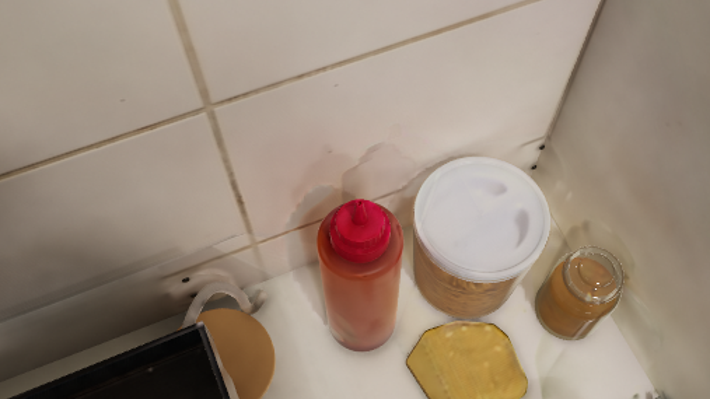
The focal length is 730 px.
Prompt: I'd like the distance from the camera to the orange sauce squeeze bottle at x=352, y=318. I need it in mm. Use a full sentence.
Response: Relative to the camera, the orange sauce squeeze bottle at x=352, y=318 sits at a depth of 748 mm.

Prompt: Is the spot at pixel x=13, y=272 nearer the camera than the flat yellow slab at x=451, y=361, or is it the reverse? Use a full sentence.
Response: The nearer to the camera, of the spot at pixel x=13, y=272 and the flat yellow slab at x=451, y=361, is the spot at pixel x=13, y=272.

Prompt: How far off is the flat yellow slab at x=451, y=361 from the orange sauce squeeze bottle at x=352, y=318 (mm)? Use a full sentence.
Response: Measured point to point, the orange sauce squeeze bottle at x=352, y=318 and the flat yellow slab at x=451, y=361 are 161 mm apart.

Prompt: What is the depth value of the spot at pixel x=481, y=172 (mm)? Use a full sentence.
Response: In camera coordinates, the spot at pixel x=481, y=172 has a depth of 783 mm.

